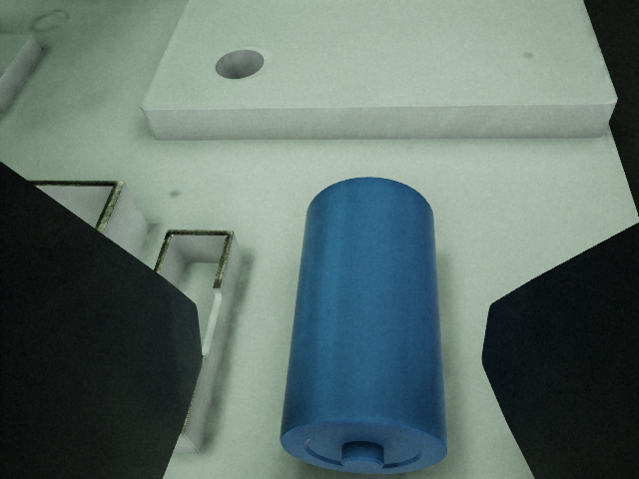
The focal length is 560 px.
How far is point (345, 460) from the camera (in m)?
0.10
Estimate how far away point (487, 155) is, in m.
0.17
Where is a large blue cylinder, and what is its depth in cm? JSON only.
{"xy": [364, 281], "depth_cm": 11.2}
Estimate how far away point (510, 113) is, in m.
0.17
